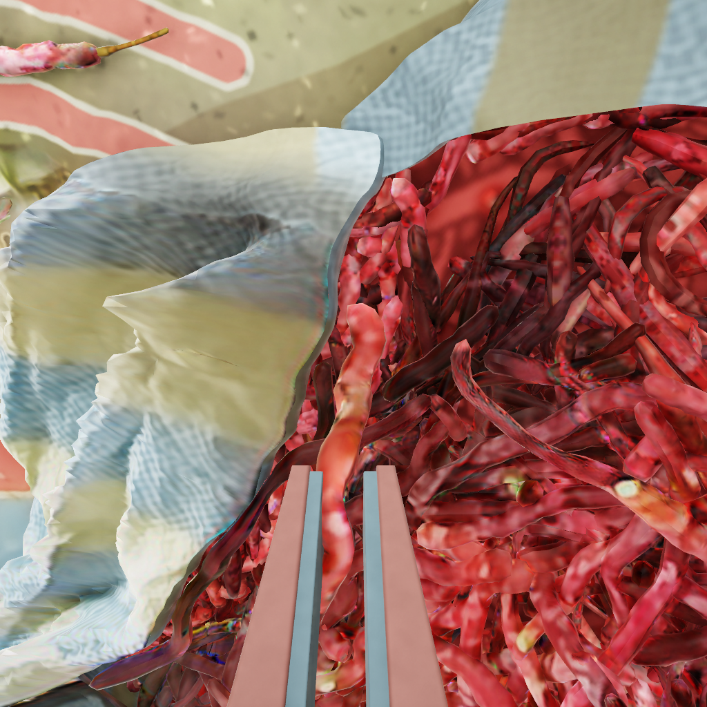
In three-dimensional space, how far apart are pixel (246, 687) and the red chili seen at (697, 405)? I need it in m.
The direct distance between pixel (246, 687) and the red chili seen at (697, 405) works out to 0.168 meters.
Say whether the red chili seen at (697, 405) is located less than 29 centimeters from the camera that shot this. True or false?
true
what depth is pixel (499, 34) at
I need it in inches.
In camera coordinates, pixel (499, 34) has a depth of 7.0 inches.
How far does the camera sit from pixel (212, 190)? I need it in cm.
The distance from the camera to pixel (212, 190) is 20.4 centimeters.
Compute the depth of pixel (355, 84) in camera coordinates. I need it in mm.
Relative to the camera, pixel (355, 84) sits at a depth of 242 millimeters.
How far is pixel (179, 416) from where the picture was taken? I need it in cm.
Seen from the camera, pixel (179, 416) lies at a depth of 20.3 centimeters.
